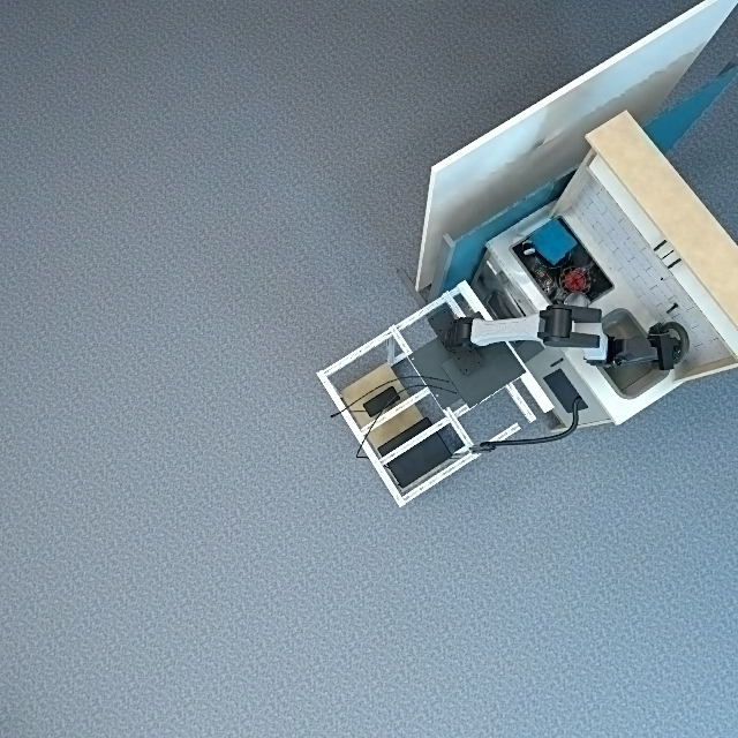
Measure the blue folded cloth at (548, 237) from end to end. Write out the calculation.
Actual size ≈ 11.0 cm
Opposite edges: (540, 228), (564, 255)
Apparent size = √((564 - 540)² + (255 - 228)²) = 36 px
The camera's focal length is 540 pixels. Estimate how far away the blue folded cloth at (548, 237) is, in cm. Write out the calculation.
Depth = focal length · actual size / apparent size = 540 · 11.0 / 36 = 165.0 cm
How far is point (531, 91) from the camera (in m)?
2.409
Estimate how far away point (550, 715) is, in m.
1.978
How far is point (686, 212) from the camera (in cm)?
117.1
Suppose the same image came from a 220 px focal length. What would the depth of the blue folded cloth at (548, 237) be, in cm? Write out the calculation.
Depth = focal length · actual size / apparent size = 220 · 11.0 / 36 = 67.2 cm
